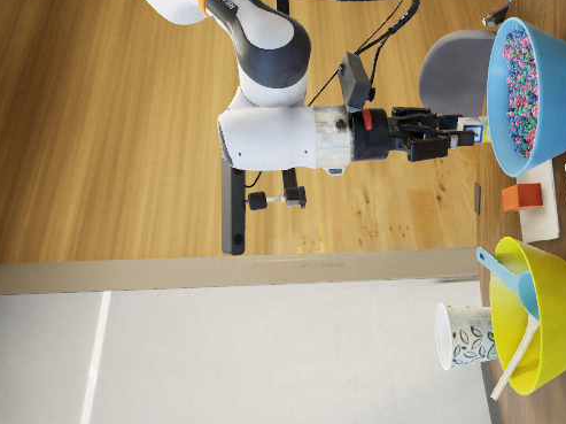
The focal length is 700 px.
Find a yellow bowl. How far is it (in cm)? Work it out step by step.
Pixel: (553, 336)
Endpoints: (536, 248), (552, 378)
Apparent size = sqrt((552 - 536)**2 + (378 - 248)**2) = 131 px
True size ~ 13.8 cm
Depth = focal length * true size / apparent size = 700 * 13.8 / 131 = 73.7 cm
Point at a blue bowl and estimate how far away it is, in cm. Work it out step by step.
Pixel: (553, 86)
Endpoints: (536, 27), (536, 166)
Apparent size = 166 - 27 = 139 px
True size ~ 14.4 cm
Depth = focal length * true size / apparent size = 700 * 14.4 / 139 = 72.5 cm
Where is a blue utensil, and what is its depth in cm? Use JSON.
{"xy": [519, 285], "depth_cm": 80.7}
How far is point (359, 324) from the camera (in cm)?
240.0
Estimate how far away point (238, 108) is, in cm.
96.7
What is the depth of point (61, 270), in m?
2.427
